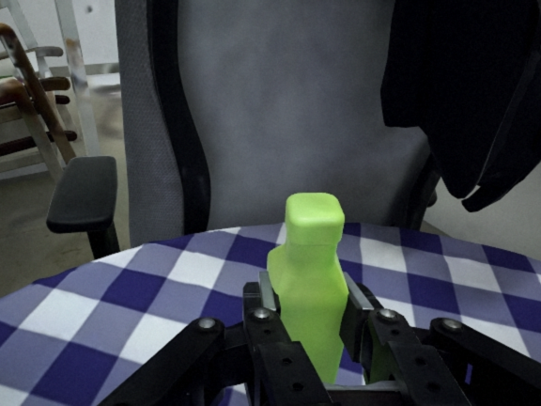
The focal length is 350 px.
In the real scene, the surface at (74, 405) and the black clothing at pixel (524, 56) are separated by 34.9 centimetres, point to point.
From the look of it, the black clothing at pixel (524, 56) is 21.6 centimetres from the camera.
Looking through the camera, the surface at (156, 351) is about 25.9 centimetres away.
Depth-wise, of the surface at (32, 276) and the surface at (306, 387), the nearer is the surface at (306, 387).
The distance between the lens and the surface at (74, 405) is 22.1 centimetres.
The vector from the surface at (306, 387) to the surface at (504, 232) has a length of 151.2 centimetres.
